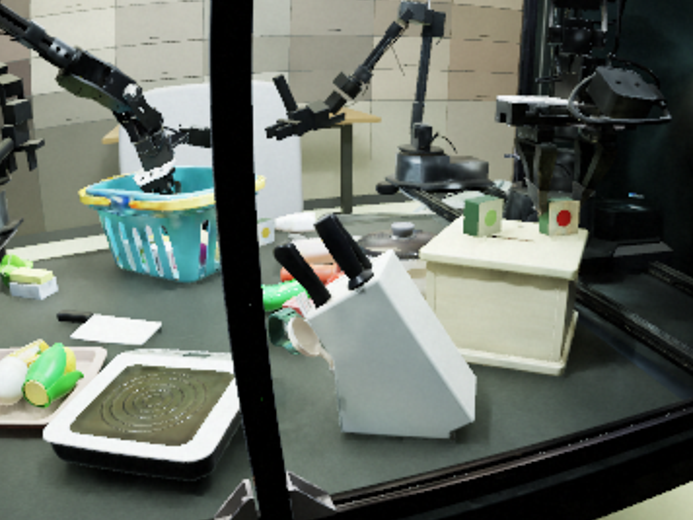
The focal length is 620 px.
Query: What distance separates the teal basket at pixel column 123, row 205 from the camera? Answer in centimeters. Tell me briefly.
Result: About 80.3 cm from the camera.
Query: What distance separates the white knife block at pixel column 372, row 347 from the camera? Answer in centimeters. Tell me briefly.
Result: About 45.2 cm from the camera.
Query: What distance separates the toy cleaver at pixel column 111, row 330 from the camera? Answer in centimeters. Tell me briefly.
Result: About 69.0 cm from the camera.
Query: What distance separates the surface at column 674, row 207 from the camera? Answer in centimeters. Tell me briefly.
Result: About 81.0 cm from the camera.
